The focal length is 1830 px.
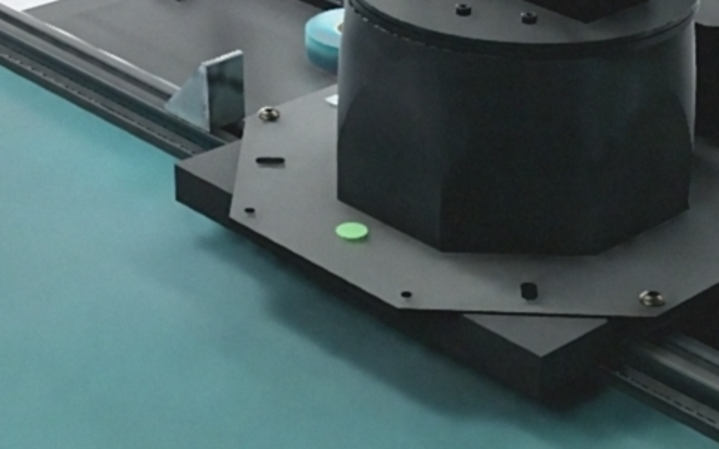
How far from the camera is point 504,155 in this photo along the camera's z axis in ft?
1.97

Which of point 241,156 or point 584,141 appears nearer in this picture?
point 584,141

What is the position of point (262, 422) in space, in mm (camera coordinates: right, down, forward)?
(-31, 63, 580)

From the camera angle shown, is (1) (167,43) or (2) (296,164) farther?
(1) (167,43)

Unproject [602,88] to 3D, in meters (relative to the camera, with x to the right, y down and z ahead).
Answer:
(0.079, -0.044, 0.595)

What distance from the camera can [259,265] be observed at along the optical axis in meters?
0.67

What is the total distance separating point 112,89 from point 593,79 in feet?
0.83

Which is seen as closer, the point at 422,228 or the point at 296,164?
the point at 422,228

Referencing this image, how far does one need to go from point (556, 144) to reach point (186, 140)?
0.20 meters

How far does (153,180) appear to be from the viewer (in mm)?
732

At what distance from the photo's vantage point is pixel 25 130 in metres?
0.77

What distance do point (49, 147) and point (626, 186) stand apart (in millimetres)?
260

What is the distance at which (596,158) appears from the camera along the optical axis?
60.3 centimetres

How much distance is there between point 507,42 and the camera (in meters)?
0.58

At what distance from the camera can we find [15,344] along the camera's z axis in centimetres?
62.0

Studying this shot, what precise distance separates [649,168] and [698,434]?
3.85 inches

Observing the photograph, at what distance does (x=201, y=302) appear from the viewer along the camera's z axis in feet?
2.12
